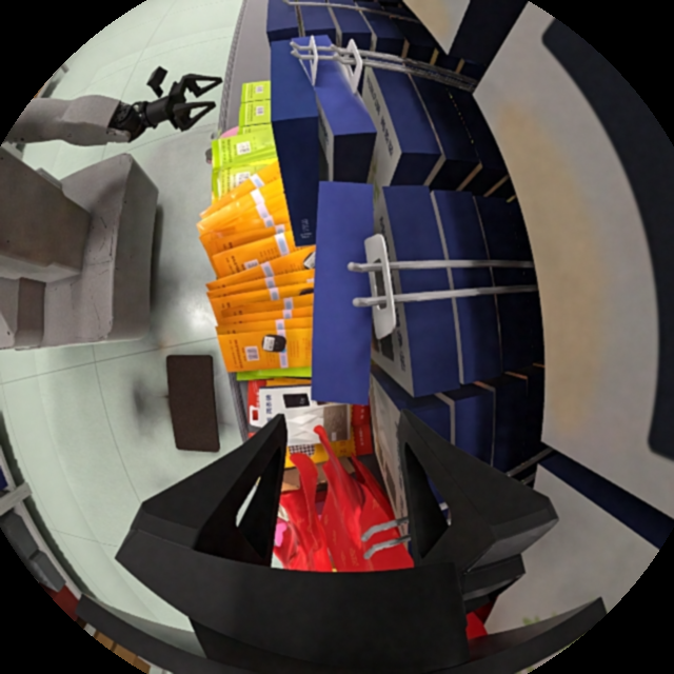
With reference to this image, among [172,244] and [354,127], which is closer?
[354,127]

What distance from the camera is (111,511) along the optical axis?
628mm

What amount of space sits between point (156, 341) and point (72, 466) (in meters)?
0.727

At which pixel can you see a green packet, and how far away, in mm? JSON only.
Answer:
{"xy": [233, 152], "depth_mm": 443}

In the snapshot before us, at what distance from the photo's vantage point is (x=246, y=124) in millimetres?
451

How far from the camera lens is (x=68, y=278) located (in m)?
0.410

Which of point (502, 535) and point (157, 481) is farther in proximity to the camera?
point (157, 481)

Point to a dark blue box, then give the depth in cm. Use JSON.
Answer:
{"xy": [341, 234], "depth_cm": 13.8}

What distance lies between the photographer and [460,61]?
0.165 metres

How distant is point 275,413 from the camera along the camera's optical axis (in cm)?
54.7

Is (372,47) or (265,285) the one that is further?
(265,285)

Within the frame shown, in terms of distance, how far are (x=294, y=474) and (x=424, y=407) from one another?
531mm

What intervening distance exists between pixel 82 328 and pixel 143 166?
64.9 centimetres

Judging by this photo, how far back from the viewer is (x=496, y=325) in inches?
5.93

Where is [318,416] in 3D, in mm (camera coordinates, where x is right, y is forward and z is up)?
(-41, 569, -175)

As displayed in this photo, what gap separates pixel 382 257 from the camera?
0.381 ft

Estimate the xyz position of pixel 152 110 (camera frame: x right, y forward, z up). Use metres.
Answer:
(-0.369, 0.299, 0.453)

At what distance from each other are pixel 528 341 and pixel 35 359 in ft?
4.625

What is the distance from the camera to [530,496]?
0.136 feet
